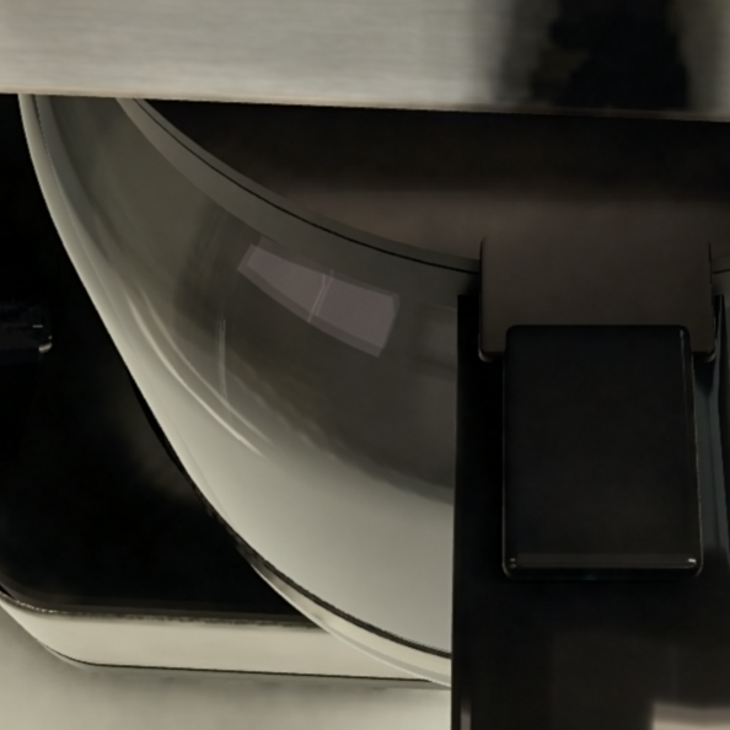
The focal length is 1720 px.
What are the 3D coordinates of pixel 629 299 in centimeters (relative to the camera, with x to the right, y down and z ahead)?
(2.4, -0.6, 15.3)

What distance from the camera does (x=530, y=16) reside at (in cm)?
12.3

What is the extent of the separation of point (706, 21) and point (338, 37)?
2.7 cm

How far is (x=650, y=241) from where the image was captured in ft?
0.509

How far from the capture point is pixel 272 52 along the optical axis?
0.428ft

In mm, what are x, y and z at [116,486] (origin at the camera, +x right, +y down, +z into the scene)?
(-45, 22, 320)

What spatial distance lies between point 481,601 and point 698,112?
0.046 meters

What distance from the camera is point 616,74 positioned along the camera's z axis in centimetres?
12.9

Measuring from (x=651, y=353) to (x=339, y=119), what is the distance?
3.7 centimetres

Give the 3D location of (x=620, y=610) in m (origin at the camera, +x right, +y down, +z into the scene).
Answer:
(0.022, 0.021, 0.146)

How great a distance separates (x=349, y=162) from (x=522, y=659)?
48 millimetres

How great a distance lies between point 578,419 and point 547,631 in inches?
0.72

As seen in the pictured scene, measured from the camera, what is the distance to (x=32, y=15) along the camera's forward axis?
0.129m

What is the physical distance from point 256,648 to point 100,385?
0.187 feet

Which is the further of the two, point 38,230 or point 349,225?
point 38,230

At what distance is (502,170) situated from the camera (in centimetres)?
15.9

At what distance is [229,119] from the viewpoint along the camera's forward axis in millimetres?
163

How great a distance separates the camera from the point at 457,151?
16.0 cm

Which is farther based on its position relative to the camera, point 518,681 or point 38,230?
point 38,230

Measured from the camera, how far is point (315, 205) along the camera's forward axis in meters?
0.160
